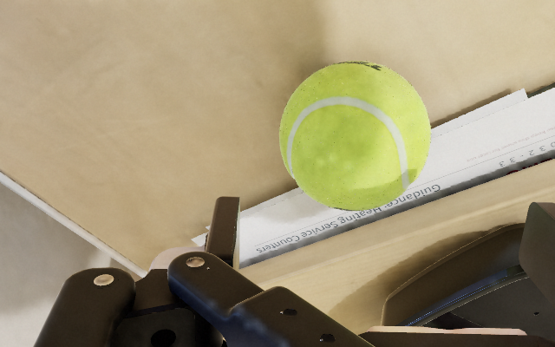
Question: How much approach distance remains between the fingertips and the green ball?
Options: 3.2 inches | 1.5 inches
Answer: 1.5 inches

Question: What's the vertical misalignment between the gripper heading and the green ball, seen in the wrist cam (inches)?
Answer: 0.3 inches up.

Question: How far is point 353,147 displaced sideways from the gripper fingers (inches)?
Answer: 0.1 inches left.

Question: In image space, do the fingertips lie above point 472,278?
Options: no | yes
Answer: yes

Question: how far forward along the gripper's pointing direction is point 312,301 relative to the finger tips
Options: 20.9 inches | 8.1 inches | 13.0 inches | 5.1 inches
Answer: 5.1 inches

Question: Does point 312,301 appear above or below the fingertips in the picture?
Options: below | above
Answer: below

